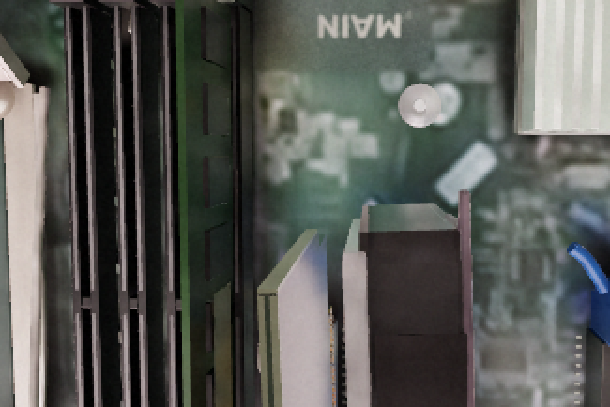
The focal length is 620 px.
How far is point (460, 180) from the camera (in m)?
0.130
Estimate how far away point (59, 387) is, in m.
0.139
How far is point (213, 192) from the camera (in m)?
0.110
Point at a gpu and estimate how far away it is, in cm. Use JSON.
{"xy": [387, 332], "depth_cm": 5.3}
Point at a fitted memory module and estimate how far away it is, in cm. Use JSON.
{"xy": [199, 304], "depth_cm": 10.7}
